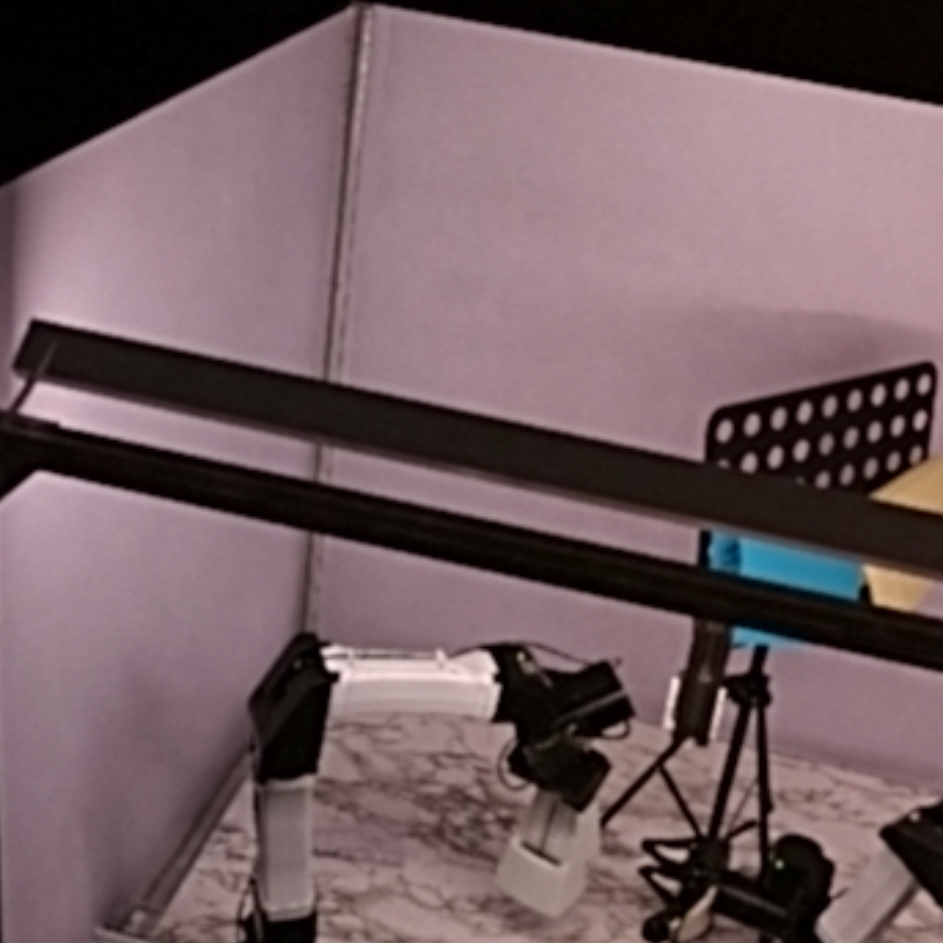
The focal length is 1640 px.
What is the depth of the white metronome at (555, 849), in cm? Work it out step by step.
Actual span: about 10.9 cm
Edge pixels: (517, 831), (596, 870)
Span in the image = sqrt((596 - 517)^2 + (870 - 831)^2) = 88 px
Depth = focal length * actual span / span in the image = 1640 * 10.9 / 88 = 203.1 cm
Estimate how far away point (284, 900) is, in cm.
176.6
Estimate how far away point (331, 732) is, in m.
2.346
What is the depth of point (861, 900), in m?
1.755
